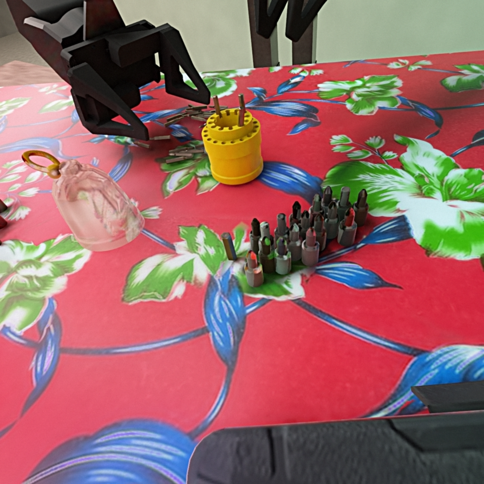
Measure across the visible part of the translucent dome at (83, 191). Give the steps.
Real size ~ 4.3 cm
Opposite edges: (58, 209), (109, 175)
Size in the image = sqrt((109 - 58)**2 + (209 - 175)**2) = 61 px
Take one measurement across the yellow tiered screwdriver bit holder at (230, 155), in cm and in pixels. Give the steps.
Real size ~ 6.6 cm
Opposite edges: (226, 109), (241, 183)
Size in the image = sqrt((241 - 226)**2 + (183 - 109)**2) = 76 px
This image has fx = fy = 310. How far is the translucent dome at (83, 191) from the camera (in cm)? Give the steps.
Distance = focal length * real size / size in the image = 310 * 4.3 / 61 = 21.9 cm
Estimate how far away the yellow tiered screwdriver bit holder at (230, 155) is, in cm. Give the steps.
Distance = focal length * real size / size in the image = 310 * 6.6 / 76 = 26.9 cm
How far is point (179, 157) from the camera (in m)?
0.32
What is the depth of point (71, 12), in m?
0.31
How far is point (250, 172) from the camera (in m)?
0.28
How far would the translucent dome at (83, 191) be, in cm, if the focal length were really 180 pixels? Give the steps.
Distance = focal length * real size / size in the image = 180 * 4.3 / 61 = 12.7 cm
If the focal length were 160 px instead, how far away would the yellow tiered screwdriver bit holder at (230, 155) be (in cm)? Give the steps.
Distance = focal length * real size / size in the image = 160 * 6.6 / 76 = 13.9 cm
